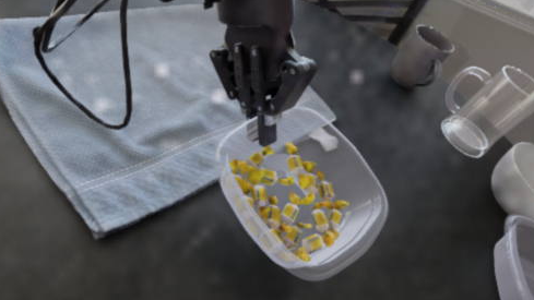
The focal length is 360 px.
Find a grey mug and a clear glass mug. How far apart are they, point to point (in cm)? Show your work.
Grey mug: at (425, 62), depth ≈ 72.2 cm
Clear glass mug: at (511, 96), depth ≈ 60.6 cm
Difference in the image plane ≈ 12.3 cm
Depth difference = 72.2 - 60.6 = 11.6 cm
Total distance = sqrt(difference in the image plane^2 + depth difference^2) = sqrt(12.3^2 + 11.6^2) = 16.9 cm
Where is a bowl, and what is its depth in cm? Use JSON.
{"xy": [523, 183], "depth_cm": 56.3}
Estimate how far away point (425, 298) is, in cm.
45.3
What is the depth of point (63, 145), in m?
0.405
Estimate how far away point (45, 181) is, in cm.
37.8
